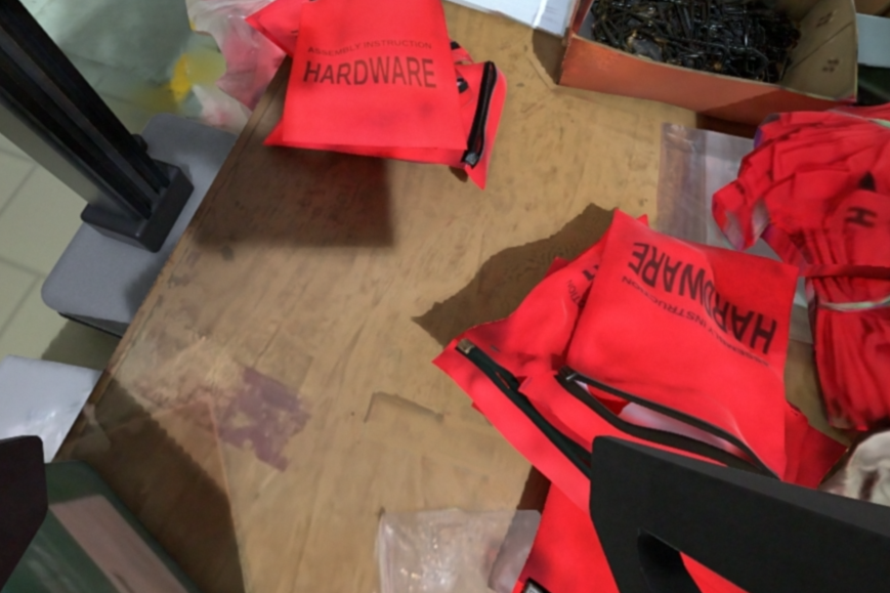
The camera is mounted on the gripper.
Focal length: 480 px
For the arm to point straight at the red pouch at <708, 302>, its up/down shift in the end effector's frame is 1.2 inches down.
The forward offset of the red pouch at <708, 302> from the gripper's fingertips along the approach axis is 8.2 inches.
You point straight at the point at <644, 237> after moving 7.2 inches right and 0.2 inches up.
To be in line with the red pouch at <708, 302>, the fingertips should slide 8.2 inches right.
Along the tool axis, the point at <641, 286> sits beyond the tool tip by 8.2 inches.
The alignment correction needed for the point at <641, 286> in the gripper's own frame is 6.5 inches right and 0.8 inches down.
